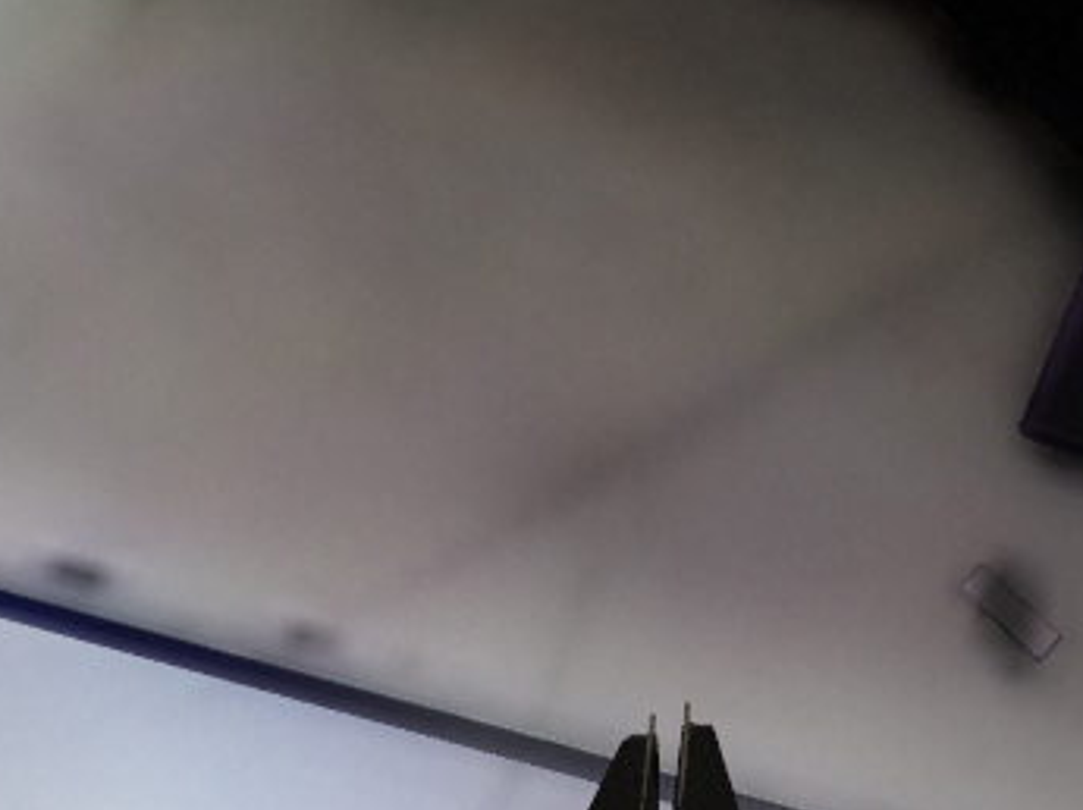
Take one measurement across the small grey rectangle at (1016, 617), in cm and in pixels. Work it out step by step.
Real size ≈ 1.1 cm
Edge pixels: (970, 571), (1051, 652)
Size in the image = sqrt((1051 - 970)^2 + (652 - 571)^2) = 115 px
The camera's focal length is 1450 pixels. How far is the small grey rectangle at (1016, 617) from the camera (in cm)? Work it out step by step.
Distance = focal length * real size / size in the image = 1450 * 1.1 / 115 = 13.9 cm
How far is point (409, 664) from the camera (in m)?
0.15
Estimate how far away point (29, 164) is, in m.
0.18
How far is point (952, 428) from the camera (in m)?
0.16
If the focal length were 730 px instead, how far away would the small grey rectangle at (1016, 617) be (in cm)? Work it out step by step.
Distance = focal length * real size / size in the image = 730 * 1.1 / 115 = 7.0 cm
